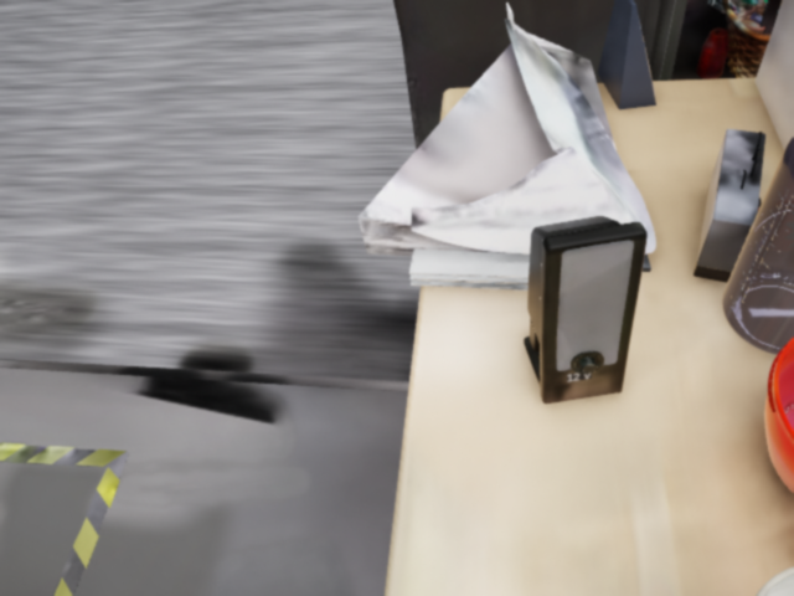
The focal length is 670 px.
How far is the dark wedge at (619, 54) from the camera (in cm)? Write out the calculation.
Actual size ~ 10.1 cm
Edges: (611, 13), (631, 107)
Apparent size = sqrt((631 - 611)**2 + (107 - 13)**2) = 96 px
Depth = focal length * actual size / apparent size = 670 * 10.1 / 96 = 70.5 cm
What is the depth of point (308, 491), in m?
1.566
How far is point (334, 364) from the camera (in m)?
1.776
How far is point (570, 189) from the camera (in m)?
0.562
